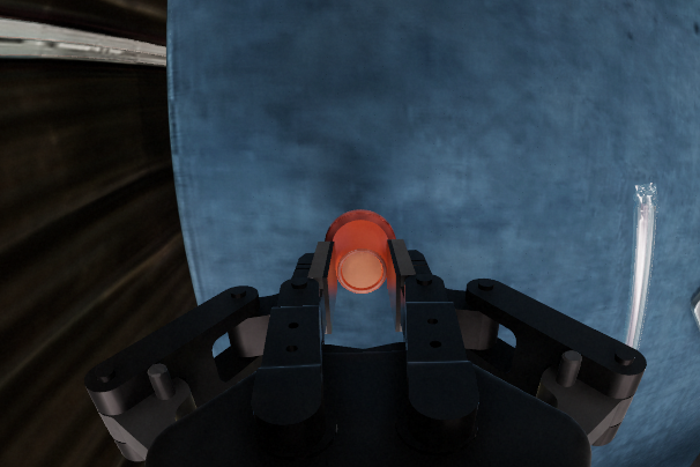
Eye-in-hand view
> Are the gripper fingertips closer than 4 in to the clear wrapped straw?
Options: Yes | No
No
